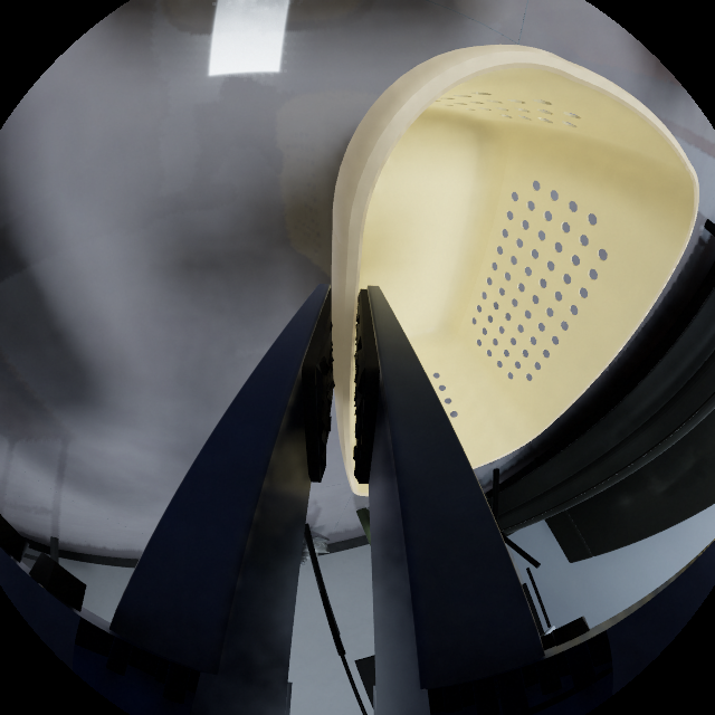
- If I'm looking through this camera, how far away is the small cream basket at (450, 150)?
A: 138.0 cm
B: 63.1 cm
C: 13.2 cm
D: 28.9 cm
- C: 13.2 cm
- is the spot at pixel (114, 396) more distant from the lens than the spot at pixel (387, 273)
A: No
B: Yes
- B: Yes
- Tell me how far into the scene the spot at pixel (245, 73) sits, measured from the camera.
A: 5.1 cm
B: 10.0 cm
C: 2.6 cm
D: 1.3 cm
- B: 10.0 cm
